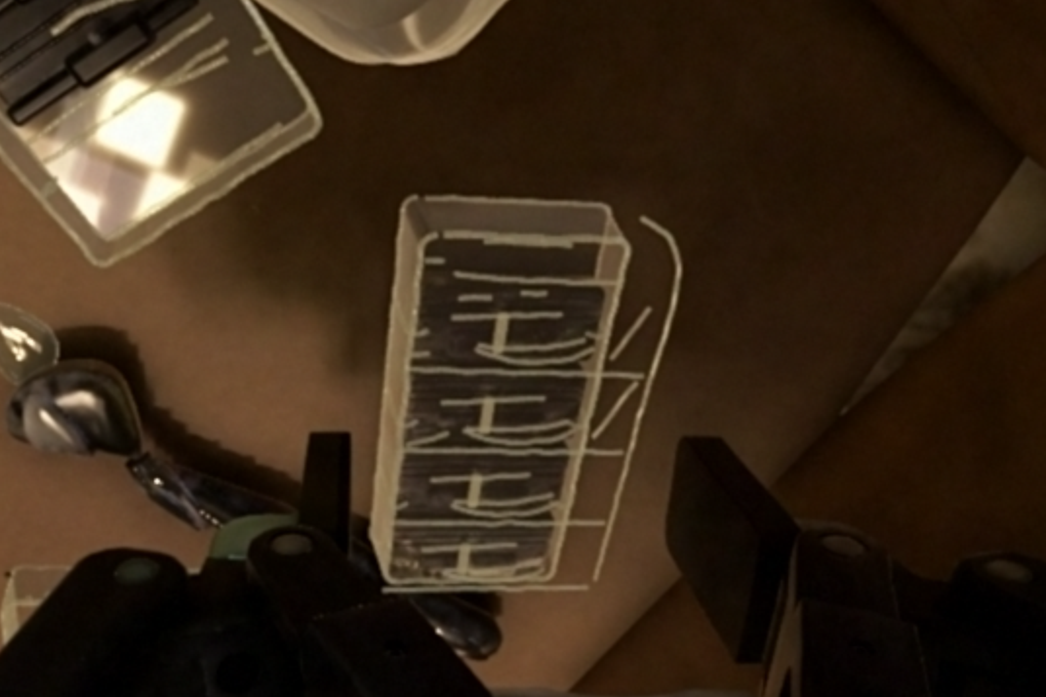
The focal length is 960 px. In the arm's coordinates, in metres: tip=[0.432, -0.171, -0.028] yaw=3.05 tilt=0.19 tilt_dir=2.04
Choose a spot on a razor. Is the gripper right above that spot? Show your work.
Razor: at (69, 414)
Where the gripper would land: (485, 424)
Gap right in the picture: about -0.078 m
Gap up in the picture: about 0.005 m
Picture right, in the arm's axes = (cos(yaw), sin(yaw)) = (cos(3.05), sin(3.05)) = (-0.996, 0.091)
Picture up, in the arm's axes = (-sin(yaw), cos(yaw)) = (-0.091, -0.996)
Move = gap right * picture right + gap up * picture up = -0.078 * (-0.996, 0.091) + 0.005 * (-0.091, -0.996) = (0.077, -0.012) m
Target = tip + move = (0.432, -0.171) + (0.077, -0.012) = (0.509, -0.183) m
Distance to move = sqrt(0.077^2 + (-0.012)^2) = 0.078 m
Lined up (within 0.02 m)? 0.078 >= 0.02, so no
